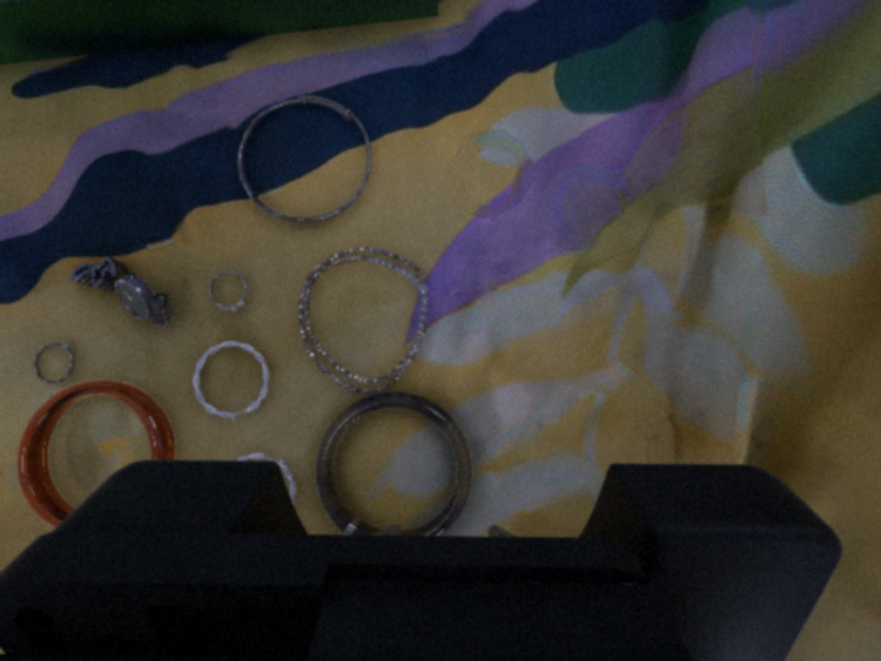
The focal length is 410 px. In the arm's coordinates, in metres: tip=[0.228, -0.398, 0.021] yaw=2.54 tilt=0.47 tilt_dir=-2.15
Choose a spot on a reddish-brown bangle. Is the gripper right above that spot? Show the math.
Reddish-brown bangle: pixel (50, 499)
Spot straight below the gripper: (446, 487)
Error right in the image ≈ -0.194 m
Error up in the image ≈ -0.006 m
Image right, in the arm's axes = (cos(yaw), sin(yaw)) = (cos(2.54), sin(2.54)) = (-0.824, 0.566)
Image up, in the arm's axes = (-sin(yaw), cos(yaw)) = (-0.566, -0.824)
Move = error right · image right + error up · image up = -0.194 · (-0.824, 0.566) + (-0.006) · (-0.566, -0.824) = (0.163, -0.105) m
New position = tip + move = (0.228, -0.398) + (0.163, -0.105) = (0.391, -0.503) m
Distance to move = √(0.163² + (-0.105)²) = 0.194 m
Lined up (within 0.02 m)? 0.194 ≥ 0.02, so no
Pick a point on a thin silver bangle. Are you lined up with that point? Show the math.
Thin silver bangle: pixel (260, 116)
Spot straight below the gripper: (446, 487)
Error right in the image ≈ -0.098 m
Error up in the image ≈ 0.190 m
Image right, in the arm's axes = (cos(yaw), sin(yaw)) = (cos(2.54), sin(2.54)) = (-0.824, 0.566)
Image up, in the arm's axes = (-sin(yaw), cos(yaw)) = (-0.566, -0.824)
Move = error right · image right + error up · image up = -0.098 · (-0.824, 0.566) + 0.190 · (-0.566, -0.824) = (-0.027, -0.212) m
New position = tip + move = (0.228, -0.398) + (-0.027, -0.212) = (0.201, -0.610) m
Distance to move = √((-0.027)² + (-0.212)²) = 0.214 m
Lined up (within 0.02 m)? 0.214 ≥ 0.02, so no
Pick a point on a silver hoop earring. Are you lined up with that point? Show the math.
Silver hoop earring: pixel (226, 344)
Spot straight below the gripper: (446, 487)
Error right in the image ≈ -0.111 m
Error up in the image ≈ 0.070 m
Image right, in the arm's axes = (cos(yaw), sin(yaw)) = (cos(2.54), sin(2.54)) = (-0.824, 0.566)
Image up, in the arm's axes = (-sin(yaw), cos(yaw)) = (-0.566, -0.824)
Move = error right · image right + error up · image up = -0.111 · (-0.824, 0.566) + 0.070 · (-0.566, -0.824) = (0.052, -0.121) m
New position = tip + move = (0.228, -0.398) + (0.052, -0.121) = (0.280, -0.519) m
Distance to move = √(0.052² + (-0.121)²) = 0.132 m
Lined up (within 0.02 m)? 0.132 ≥ 0.02, so no
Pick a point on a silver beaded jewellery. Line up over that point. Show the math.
Silver beaded jewellery: pixel (410, 354)
Spot straight below the gripper: (446, 487)
Error right in the image ≈ -0.017 m
Error up in the image ≈ 0.066 m
Image right, in the arm's axes = (cos(yaw), sin(yaw)) = (cos(2.54), sin(2.54)) = (-0.824, 0.566)
Image up, in the arm's axes = (-sin(yaw), cos(yaw)) = (-0.566, -0.824)
Move = error right · image right + error up · image up = -0.017 · (-0.824, 0.566) + 0.066 · (-0.566, -0.824) = (-0.023, -0.064) m
New position = tip + move = (0.228, -0.398) + (-0.023, -0.064) = (0.205, -0.462) m
Distance to move = √((-0.023)² + (-0.064)²) = 0.068 m
Already lined up (within 0.02 m)? 0.068 ≥ 0.02, so no
